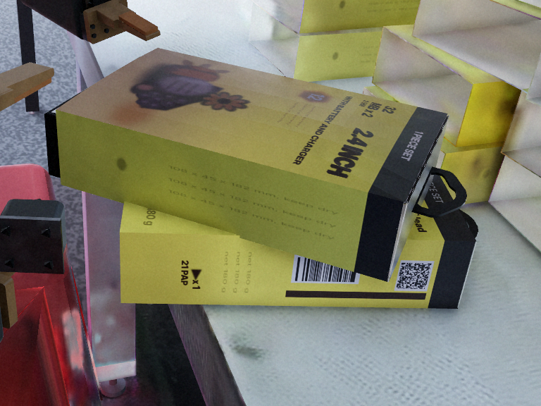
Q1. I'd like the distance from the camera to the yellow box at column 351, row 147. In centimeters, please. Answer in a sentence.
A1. From the viewpoint of this photo, the yellow box at column 351, row 147 is 37.0 cm away.

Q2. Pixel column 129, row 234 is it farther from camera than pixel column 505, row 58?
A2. no

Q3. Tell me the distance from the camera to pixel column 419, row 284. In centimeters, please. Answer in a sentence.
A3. Along the camera's viewing axis, pixel column 419, row 284 is 40.4 cm out.

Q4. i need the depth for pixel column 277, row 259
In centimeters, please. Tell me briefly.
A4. Pixel column 277, row 259 sits 38.7 cm from the camera.

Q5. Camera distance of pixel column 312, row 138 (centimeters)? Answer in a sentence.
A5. The estimated depth of pixel column 312, row 138 from the camera is 37.5 cm.

